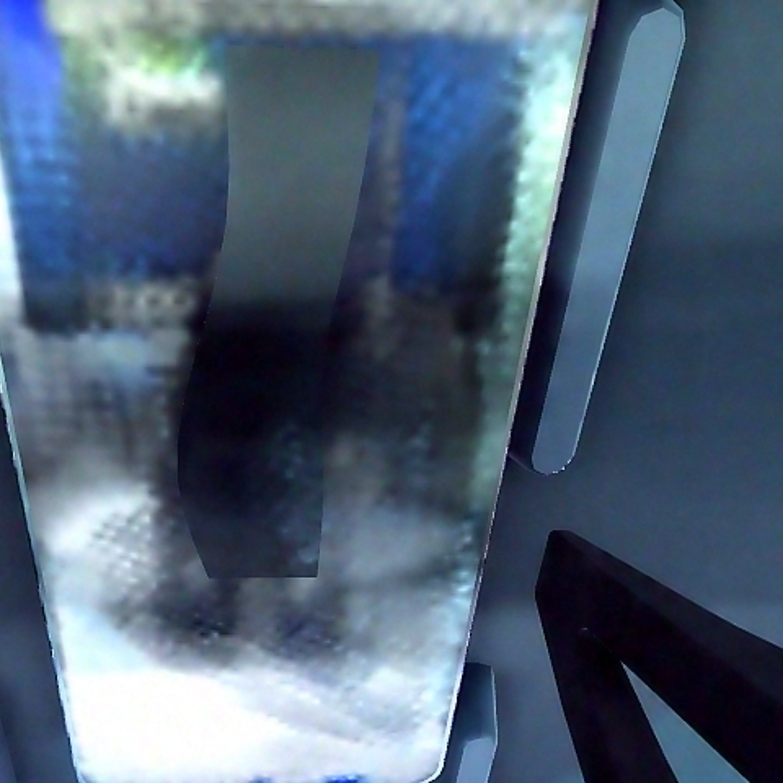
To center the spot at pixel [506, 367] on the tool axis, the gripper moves 0.036 m right and 0.031 m up.
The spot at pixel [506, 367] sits 0.048 m from the gripper's fingertips.
